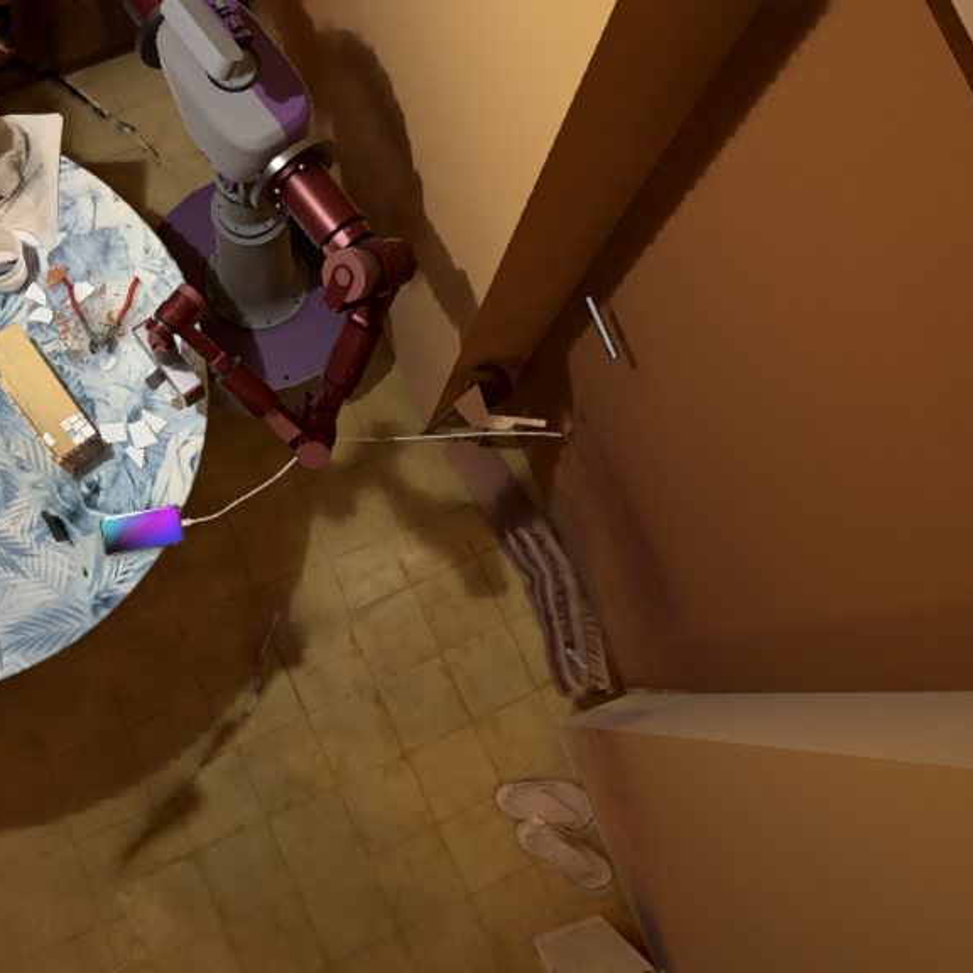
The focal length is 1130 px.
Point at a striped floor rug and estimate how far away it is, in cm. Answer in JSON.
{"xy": [483, 467], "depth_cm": 302.8}
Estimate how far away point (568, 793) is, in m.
2.90
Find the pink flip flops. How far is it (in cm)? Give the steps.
Pixel: (549, 811)
Edges: (530, 777), (585, 886)
Span in the image = √((585 - 530)² + (886 - 777)²) = 122 px
True span ≈ 30.1 cm
Distance = focal length × true span / span in the image = 1130 × 30.1 / 122 = 278.8 cm
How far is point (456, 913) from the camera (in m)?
2.83
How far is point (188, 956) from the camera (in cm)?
276.6
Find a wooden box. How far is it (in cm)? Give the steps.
Pixel: (10, 365)
Edges: (18, 412), (60, 382)
Span in the image = √((60 - 18)² + (412 - 382)²) = 52 px
True span ≈ 9.6 cm
Distance = focal length × true span / span in the image = 1130 × 9.6 / 52 = 208.6 cm
